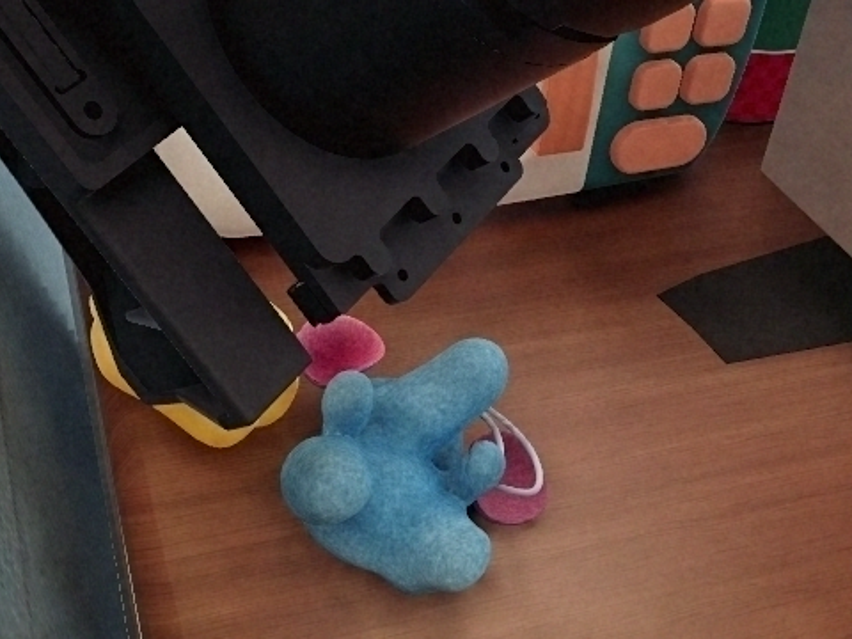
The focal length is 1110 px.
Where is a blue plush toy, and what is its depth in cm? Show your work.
Position in the image: (382, 449)
Edge pixels: (402, 592), (428, 362)
Apparent size = √((428 − 402)² + (592 − 362)²) = 231 px
True size ≈ 5.6 cm
Depth = focal length × true size ÷ apparent size = 1110 × 5.6 ÷ 231 = 26.9 cm
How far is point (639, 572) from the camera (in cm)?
28.0
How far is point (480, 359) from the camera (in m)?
0.272
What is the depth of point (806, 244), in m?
0.393
